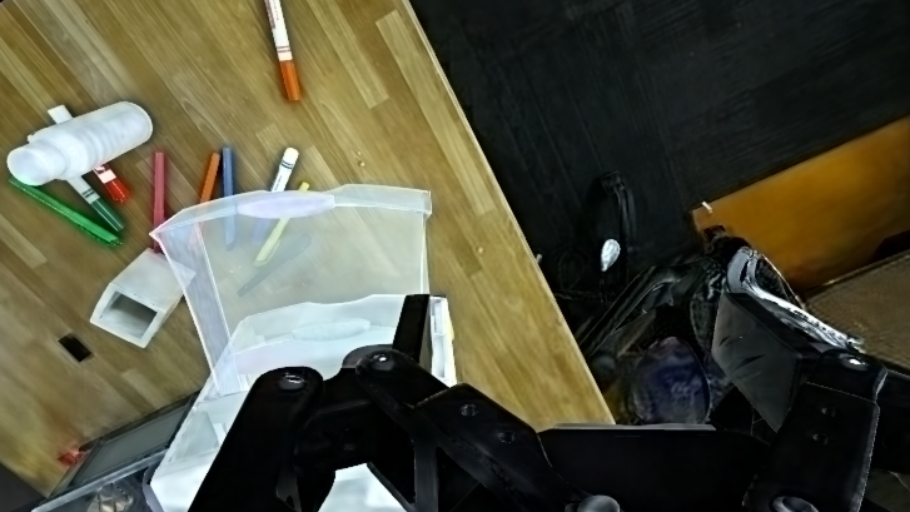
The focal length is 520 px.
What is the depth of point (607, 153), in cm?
143.0
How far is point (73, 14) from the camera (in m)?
0.550
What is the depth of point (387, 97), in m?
0.605
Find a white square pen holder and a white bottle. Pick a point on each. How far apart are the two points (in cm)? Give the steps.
White square pen holder: at (144, 312), depth ≈ 66.8 cm
White bottle: at (79, 137), depth ≈ 48.2 cm
Gap in the image plane ≈ 18.8 cm
Depth gap = 66.8 - 48.2 = 18.6 cm
Straight-line distance = √(gap in the image plane² + depth gap²) = √(18.8² + 18.6²) = 26.4 cm
